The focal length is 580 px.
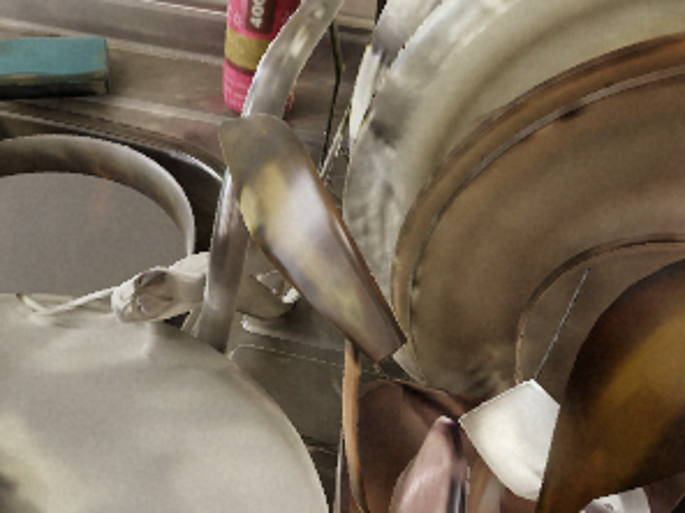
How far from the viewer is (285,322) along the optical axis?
35.9cm

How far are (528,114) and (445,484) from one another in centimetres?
12.2

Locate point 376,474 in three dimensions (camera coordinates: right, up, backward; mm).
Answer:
(13, -92, -243)

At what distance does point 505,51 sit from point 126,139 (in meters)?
0.375

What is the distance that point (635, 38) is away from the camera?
0.237 metres

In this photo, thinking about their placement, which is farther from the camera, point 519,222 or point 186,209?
point 186,209

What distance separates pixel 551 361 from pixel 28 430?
20.4 centimetres

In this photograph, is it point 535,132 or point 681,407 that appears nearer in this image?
point 681,407

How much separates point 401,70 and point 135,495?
18.3cm

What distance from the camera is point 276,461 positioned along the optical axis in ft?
0.655

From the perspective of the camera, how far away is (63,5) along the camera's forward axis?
0.582 m

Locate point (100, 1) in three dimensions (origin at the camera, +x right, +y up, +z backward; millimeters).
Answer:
(-246, 259, -574)

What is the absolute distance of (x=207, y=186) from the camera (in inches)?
19.51

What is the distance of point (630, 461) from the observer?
0.417 ft

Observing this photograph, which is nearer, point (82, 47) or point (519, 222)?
point (519, 222)

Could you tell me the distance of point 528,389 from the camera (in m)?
0.163

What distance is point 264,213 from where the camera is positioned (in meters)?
0.121
